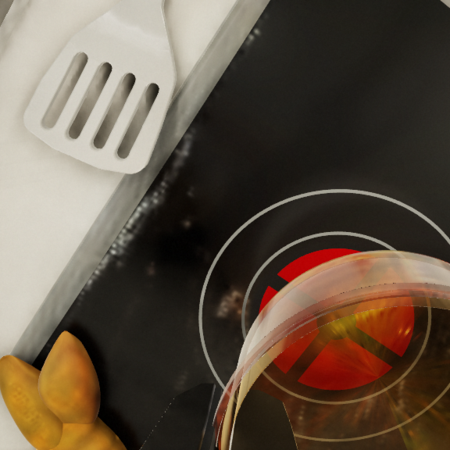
How far laterally do the gripper fingers have to travel to be aligned with the orange toy @ 37,395?
A: left 68 millimeters B: right 68 millimeters
A
how far left right up down to get on the grey spatula @ 123,30
A: right 33 millimeters, up 96 millimeters B: left 33 millimeters, up 96 millimeters C: left 33 millimeters, down 96 millimeters D: right 33 millimeters, down 96 millimeters
B
how far forward must the claw go to be level with the orange toy @ 37,395
A: 70 millimeters B: 38 millimeters C: 21 millimeters D: 130 millimeters
B
For this image, determine the depth of the grey spatula @ 123,30.
A: 229 millimeters B: 162 millimeters
B
